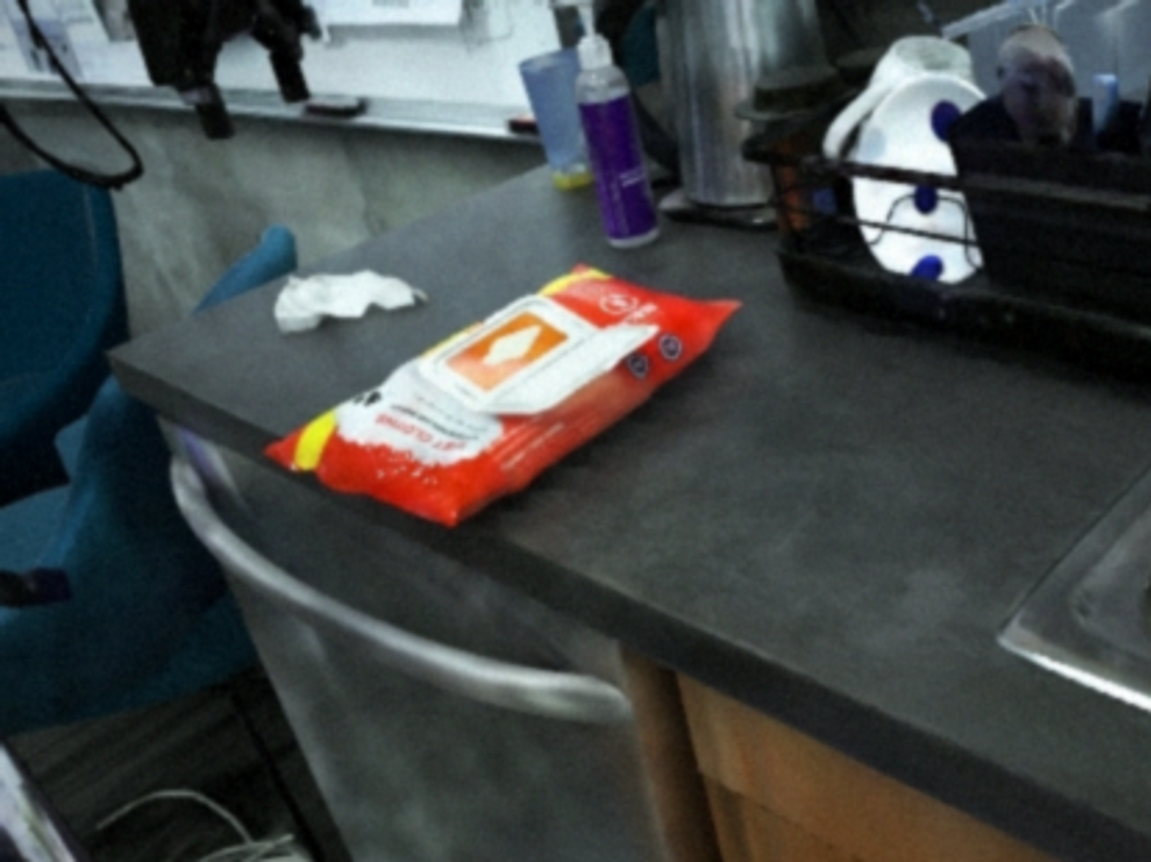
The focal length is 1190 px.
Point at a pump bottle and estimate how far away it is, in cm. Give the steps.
Position in the image: (624, 182)
Edge pixels: (582, 127), (636, 114)
Span in pixels = sqrt((636 - 582)^2 + (127 - 114)^2) = 56 px
Actual span: about 4.7 cm
Depth = focal length * actual span / span in pixels = 1190 * 4.7 / 56 = 99.9 cm
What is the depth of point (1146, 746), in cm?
46.1
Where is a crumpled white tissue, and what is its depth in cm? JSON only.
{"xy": [298, 293], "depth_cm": 109.0}
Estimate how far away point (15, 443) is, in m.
1.930
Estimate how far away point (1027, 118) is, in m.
0.633
